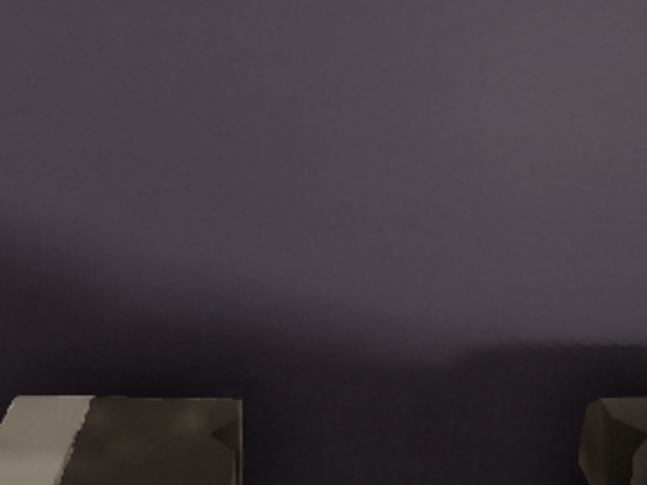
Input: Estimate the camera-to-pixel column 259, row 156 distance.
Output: approximately 9.0 cm
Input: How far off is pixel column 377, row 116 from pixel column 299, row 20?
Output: approximately 1.0 cm
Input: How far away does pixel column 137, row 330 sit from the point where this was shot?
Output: approximately 9.1 cm
